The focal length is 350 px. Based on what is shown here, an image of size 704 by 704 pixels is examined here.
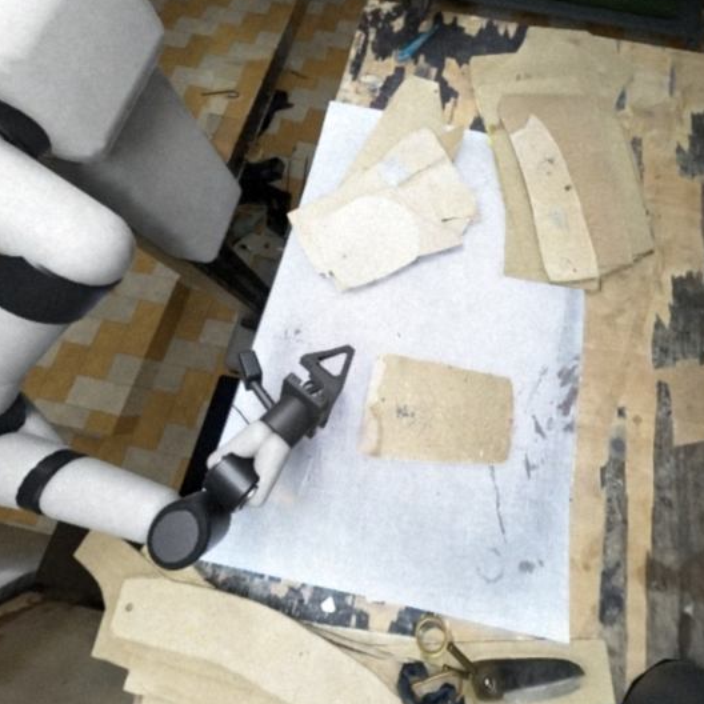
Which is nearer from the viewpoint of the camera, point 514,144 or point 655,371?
point 655,371

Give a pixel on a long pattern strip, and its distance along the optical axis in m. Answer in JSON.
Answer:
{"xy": [364, 698], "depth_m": 0.532}

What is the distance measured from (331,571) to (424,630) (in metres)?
0.161

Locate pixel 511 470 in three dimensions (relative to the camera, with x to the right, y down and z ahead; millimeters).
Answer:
(270, 184, 567)

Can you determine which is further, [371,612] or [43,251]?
[371,612]

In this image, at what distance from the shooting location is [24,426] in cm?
49.0

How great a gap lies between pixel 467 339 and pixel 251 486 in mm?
403

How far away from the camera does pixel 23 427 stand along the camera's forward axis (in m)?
0.489

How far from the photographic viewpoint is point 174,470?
158.3 cm

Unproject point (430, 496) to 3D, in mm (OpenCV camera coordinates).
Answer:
(135, 220, 577)

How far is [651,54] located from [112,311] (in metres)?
1.990

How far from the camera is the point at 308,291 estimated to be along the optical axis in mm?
660

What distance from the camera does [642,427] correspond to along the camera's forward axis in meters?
0.551

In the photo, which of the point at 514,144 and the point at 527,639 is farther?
the point at 514,144

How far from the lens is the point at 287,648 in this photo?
1.812 ft

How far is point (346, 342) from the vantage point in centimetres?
63.7

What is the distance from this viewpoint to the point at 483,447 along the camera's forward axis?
1.885 feet

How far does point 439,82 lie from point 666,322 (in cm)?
69.6
